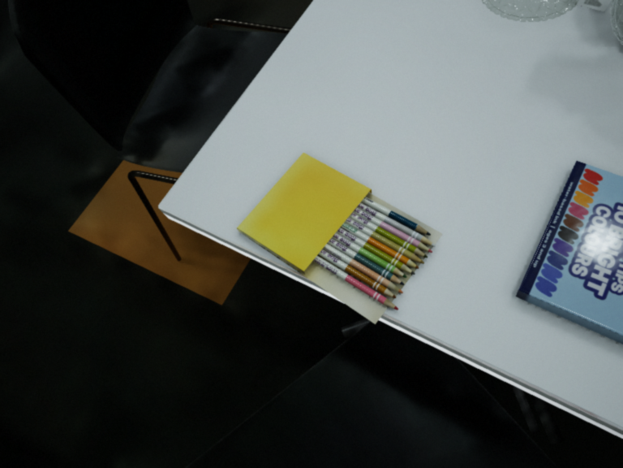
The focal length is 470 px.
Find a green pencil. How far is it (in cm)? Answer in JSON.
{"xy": [392, 270], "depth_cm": 47.0}
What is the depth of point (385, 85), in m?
0.595
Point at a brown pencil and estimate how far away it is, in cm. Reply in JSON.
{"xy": [341, 265], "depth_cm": 48.1}
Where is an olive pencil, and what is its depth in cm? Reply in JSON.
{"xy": [380, 231], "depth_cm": 49.2}
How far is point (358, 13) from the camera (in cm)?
66.5
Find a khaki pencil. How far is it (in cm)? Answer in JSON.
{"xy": [390, 244], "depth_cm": 48.3}
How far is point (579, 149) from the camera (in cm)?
50.9
